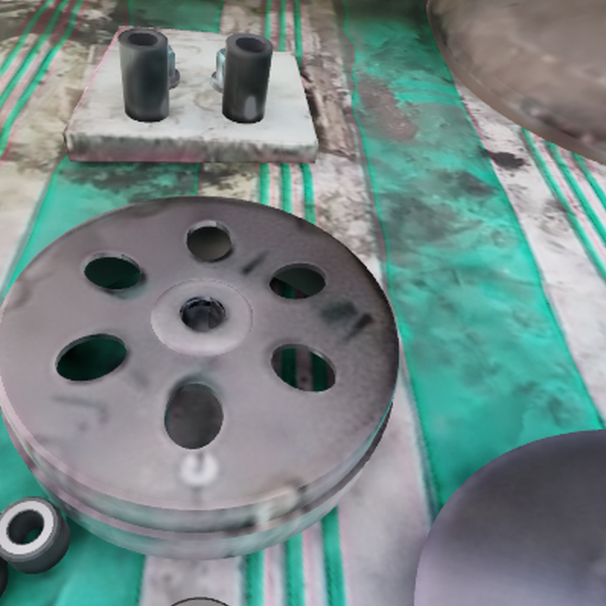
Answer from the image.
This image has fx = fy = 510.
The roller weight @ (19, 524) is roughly 2 centimetres across.
